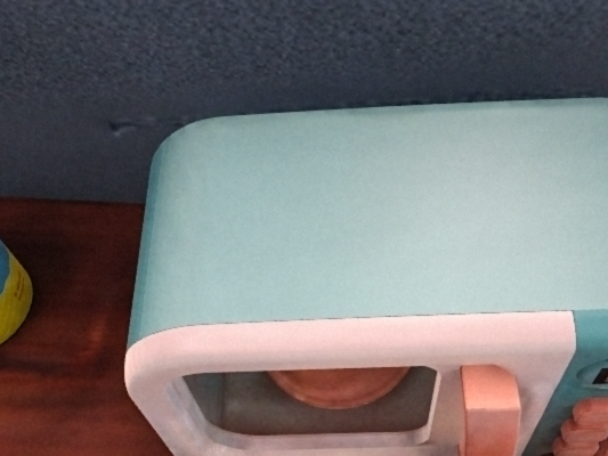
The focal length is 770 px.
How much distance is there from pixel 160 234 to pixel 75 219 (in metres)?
0.21

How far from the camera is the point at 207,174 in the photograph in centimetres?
28.7

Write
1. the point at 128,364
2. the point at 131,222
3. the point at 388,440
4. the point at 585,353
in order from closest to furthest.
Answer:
the point at 585,353
the point at 128,364
the point at 388,440
the point at 131,222

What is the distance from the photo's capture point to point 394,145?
286 mm

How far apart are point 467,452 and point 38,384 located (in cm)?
24.2

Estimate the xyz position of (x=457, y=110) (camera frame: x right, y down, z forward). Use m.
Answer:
(0.059, -0.045, 0.293)

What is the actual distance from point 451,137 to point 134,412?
224 millimetres

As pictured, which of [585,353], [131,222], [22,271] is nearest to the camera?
[585,353]

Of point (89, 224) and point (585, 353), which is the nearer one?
point (585, 353)

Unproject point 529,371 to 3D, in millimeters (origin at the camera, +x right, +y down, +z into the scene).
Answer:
(76, 48, 258)

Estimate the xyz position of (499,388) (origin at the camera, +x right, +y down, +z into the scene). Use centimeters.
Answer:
(6.6, 5.4, 25.9)

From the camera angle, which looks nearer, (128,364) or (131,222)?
(128,364)

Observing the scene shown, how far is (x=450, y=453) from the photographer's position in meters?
0.34

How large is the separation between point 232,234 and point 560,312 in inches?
4.48

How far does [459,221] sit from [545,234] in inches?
1.16

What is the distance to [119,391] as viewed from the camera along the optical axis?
406 mm

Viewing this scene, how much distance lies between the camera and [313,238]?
10.51 inches

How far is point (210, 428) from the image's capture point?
0.34 m

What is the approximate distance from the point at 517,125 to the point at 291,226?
9.4 cm

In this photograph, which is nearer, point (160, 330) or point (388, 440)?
point (160, 330)

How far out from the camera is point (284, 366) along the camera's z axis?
254 millimetres

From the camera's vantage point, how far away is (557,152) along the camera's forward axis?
28.0 cm

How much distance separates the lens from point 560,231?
261 millimetres
